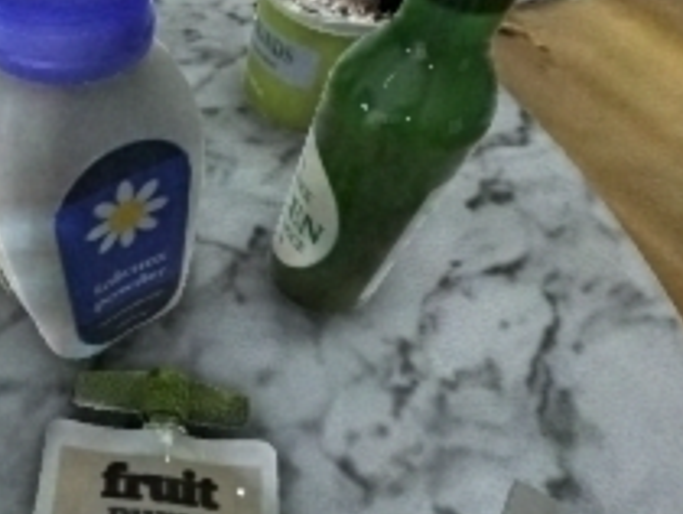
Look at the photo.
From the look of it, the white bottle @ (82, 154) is 10.7cm from the camera.
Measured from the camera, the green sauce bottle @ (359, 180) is 17.0cm away.
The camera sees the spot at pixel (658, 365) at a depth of 26.6cm.
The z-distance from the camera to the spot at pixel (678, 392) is 26.1cm.
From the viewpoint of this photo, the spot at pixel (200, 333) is 20.2cm away.
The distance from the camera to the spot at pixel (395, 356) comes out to 22.7cm.
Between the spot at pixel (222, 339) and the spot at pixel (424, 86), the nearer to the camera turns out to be the spot at pixel (424, 86).
